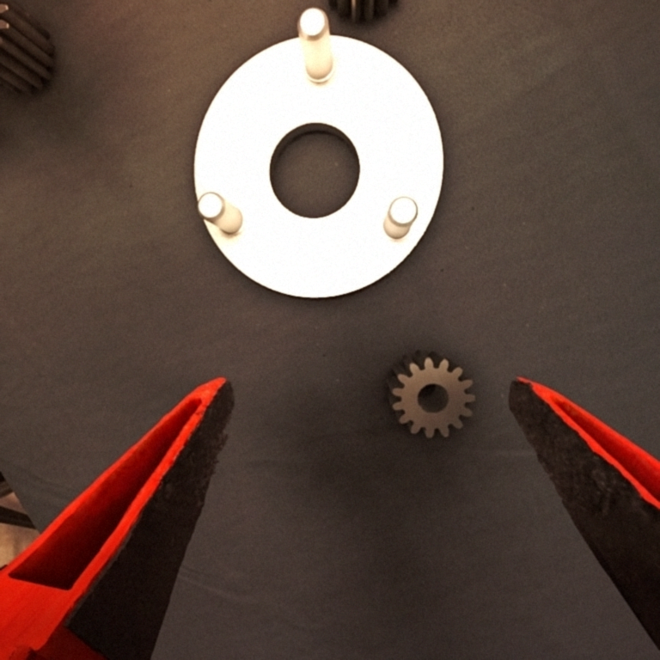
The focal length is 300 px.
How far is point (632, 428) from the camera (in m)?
0.171
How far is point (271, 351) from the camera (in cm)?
18.5
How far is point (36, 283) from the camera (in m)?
0.195
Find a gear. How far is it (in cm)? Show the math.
Position in the image: (449, 372)
Edges: (394, 364), (460, 420)
Apparent size = √((460 − 394)² + (420 − 364)²) = 87 px
Physical size ≈ 4.5 cm
Depth = focal length × physical size / apparent size = 300 × 4.5 / 87 = 15.5 cm
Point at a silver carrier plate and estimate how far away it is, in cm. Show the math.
Position in the image: (277, 109)
Edges: (227, 257), (410, 74)
Apparent size = √((410 − 227)² + (257 − 74)²) = 259 px
Physical size ≈ 13.7 cm
Depth = focal length × physical size / apparent size = 300 × 13.7 / 259 = 15.9 cm
